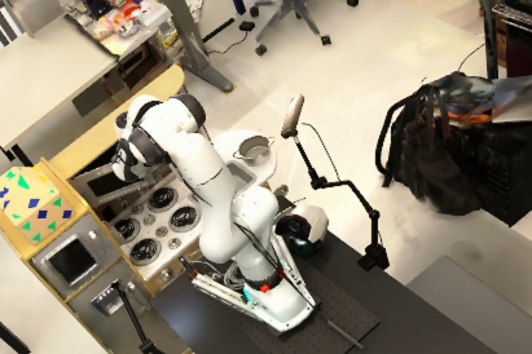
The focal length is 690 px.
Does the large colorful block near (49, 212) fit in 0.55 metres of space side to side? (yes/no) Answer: Yes.
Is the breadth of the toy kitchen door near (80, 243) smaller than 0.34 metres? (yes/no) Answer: Yes.
